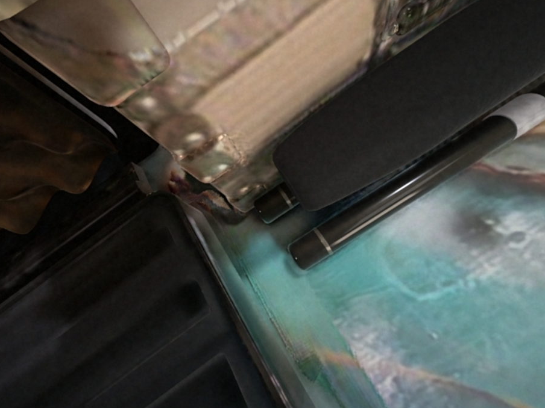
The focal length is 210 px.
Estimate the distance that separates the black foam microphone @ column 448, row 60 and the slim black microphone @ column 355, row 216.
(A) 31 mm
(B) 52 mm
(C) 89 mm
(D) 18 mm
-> C
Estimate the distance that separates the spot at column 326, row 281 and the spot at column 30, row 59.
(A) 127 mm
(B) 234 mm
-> B
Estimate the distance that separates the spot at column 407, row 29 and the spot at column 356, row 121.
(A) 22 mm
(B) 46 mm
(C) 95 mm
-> B
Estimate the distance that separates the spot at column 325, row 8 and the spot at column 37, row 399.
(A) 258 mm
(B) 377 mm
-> A
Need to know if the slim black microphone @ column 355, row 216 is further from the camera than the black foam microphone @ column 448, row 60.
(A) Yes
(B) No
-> A
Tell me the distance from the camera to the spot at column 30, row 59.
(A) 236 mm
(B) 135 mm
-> B
